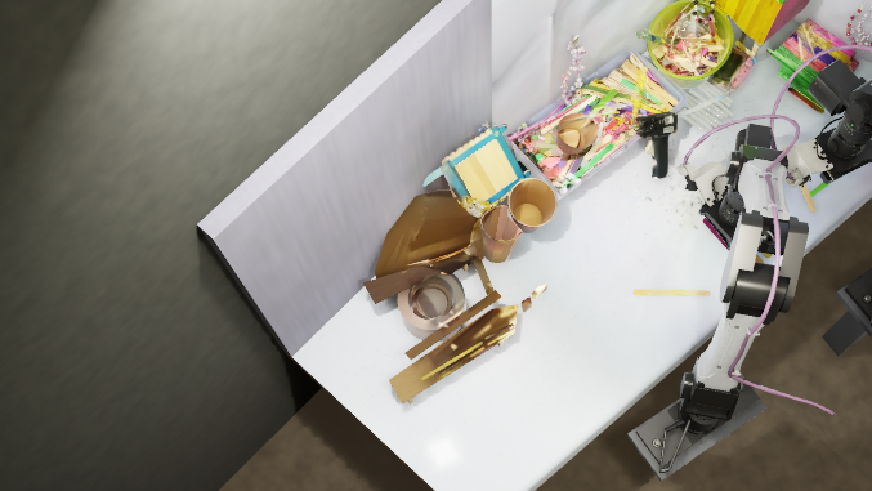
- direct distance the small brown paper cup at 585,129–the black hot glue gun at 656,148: 0.13 m
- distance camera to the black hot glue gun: 1.76 m
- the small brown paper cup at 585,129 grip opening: 0.08 m
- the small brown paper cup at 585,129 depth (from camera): 1.76 m
